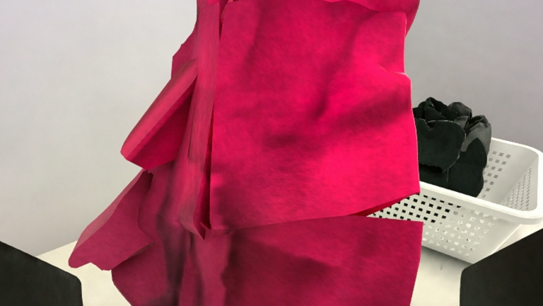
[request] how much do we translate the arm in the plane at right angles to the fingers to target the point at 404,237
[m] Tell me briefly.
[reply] Approximately 0.035 metres right and 0.007 metres up.
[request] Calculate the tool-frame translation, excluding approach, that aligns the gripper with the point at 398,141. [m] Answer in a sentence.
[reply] Shift 0.036 metres right and 0.029 metres up.
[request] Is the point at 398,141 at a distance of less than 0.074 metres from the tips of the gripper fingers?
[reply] Yes
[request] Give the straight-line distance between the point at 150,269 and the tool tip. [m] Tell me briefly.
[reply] Something like 0.080 metres.
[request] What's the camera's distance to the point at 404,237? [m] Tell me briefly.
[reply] 0.106 metres or so.
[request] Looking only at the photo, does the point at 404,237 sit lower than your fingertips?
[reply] No.
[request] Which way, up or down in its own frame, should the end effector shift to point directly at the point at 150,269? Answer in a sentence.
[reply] It's down.
